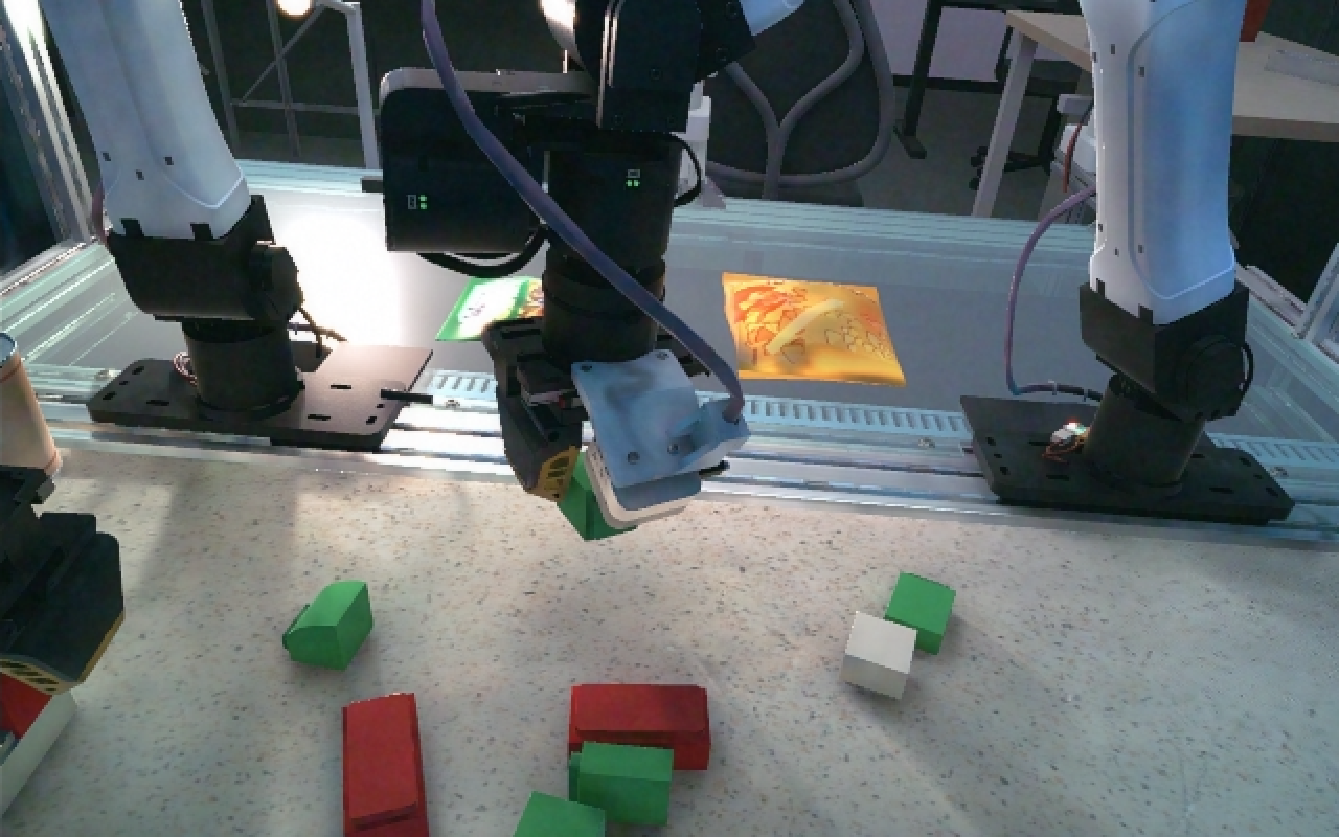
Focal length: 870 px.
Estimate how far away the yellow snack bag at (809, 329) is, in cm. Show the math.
Real size ~ 13.5 cm
Edges: (730, 325), (888, 333)
Size in the image = sqrt((888 - 730)**2 + (333 - 325)**2) = 158 px
Depth = focal length * real size / size in the image = 870 * 13.5 / 158 = 74.3 cm
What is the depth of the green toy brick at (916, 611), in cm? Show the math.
Real size ~ 3.2 cm
Edges: (889, 603), (947, 622)
Size in the image = sqrt((947 - 889)**2 + (622 - 603)**2) = 61 px
Depth = focal length * real size / size in the image = 870 * 3.2 / 61 = 45.6 cm
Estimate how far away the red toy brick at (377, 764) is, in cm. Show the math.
Real size ~ 3.2 cm
Edges: (343, 765), (422, 764)
Size in the image = sqrt((422 - 343)**2 + (765 - 764)**2) = 79 px
Depth = focal length * real size / size in the image = 870 * 3.2 / 79 = 35.2 cm
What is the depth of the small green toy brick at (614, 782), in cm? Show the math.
Real size ~ 4.3 cm
Edges: (569, 778), (671, 788)
Size in the image = sqrt((671 - 569)**2 + (788 - 778)**2) = 102 px
Depth = focal length * real size / size in the image = 870 * 4.3 / 102 = 36.7 cm
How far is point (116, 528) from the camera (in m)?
0.511
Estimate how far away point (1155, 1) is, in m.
0.388
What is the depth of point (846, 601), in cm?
49.8
